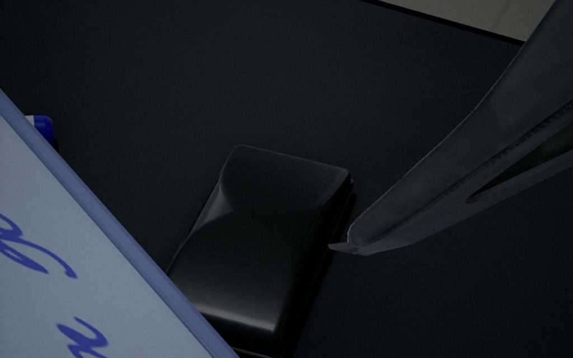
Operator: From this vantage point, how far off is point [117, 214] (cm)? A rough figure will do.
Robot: 55cm.
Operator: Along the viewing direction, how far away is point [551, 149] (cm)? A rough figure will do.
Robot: 22cm.
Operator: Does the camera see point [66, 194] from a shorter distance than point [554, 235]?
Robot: Yep.
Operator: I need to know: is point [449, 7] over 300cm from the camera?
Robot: Nope.
